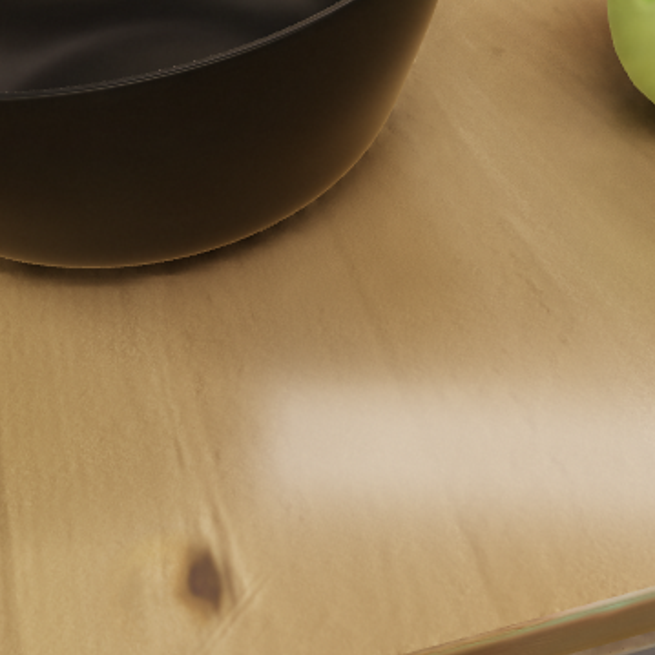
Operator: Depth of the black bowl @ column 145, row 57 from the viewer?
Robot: 0.309 m
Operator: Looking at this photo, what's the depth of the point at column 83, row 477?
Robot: 0.206 m
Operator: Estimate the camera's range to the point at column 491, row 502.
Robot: 0.196 m
